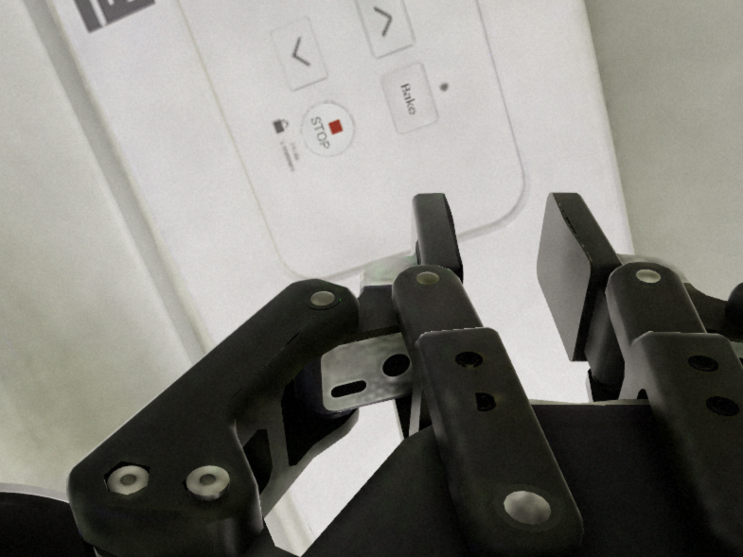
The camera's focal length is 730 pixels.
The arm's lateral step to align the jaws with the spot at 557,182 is 37 mm right.
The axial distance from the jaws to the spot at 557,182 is 82 mm.
